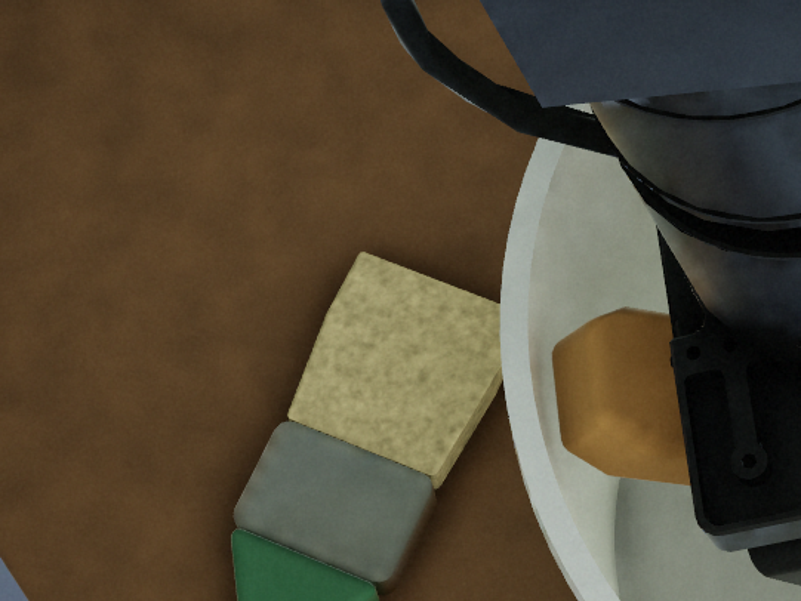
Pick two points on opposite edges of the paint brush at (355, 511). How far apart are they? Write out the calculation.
Real span: about 4.1 cm
Edge pixels: (256, 464), (418, 541)
Apparent span = sqrt((418 - 256)^2 + (541 - 464)^2) = 179 px
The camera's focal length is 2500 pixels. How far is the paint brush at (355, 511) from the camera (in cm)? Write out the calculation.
Distance = focal length * real span / apparent span = 2500 * 4.1 / 179 = 57.3 cm
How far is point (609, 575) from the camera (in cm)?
53.8
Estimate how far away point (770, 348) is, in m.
0.39
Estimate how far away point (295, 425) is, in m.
0.57
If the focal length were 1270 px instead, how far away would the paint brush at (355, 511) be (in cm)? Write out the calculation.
Distance = focal length * real span / apparent span = 1270 * 4.1 / 179 = 29.1 cm
